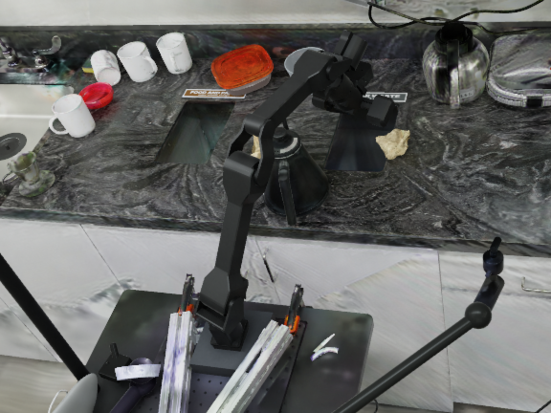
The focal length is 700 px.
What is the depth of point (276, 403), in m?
1.366
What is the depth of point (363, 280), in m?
1.643
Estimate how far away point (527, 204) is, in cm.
146.5
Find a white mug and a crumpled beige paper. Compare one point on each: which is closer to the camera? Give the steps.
White mug: pixel (137, 62), depth ≈ 192.0 cm
Crumpled beige paper: pixel (391, 143), depth ≈ 161.6 cm
Comparison: 161.6 < 192.0
Closer to the camera: crumpled beige paper
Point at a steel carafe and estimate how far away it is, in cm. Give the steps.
Location: (452, 68)
Edge pixels: (453, 40), (458, 107)
Span in the image = √((458 − 453)² + (107 − 40)²) = 67 px
Actual span ≈ 15.7 cm
Distance = focal length × actual span / span in the image = 700 × 15.7 / 67 = 164.0 cm
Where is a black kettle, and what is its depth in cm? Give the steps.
Location: (301, 196)
Edge pixels: (266, 206), (318, 166)
Span in the image = √((318 − 266)² + (206 − 166)²) = 66 px
Actual span ≈ 15.0 cm
Distance = focal length × actual span / span in the image = 700 × 15.0 / 66 = 159.1 cm
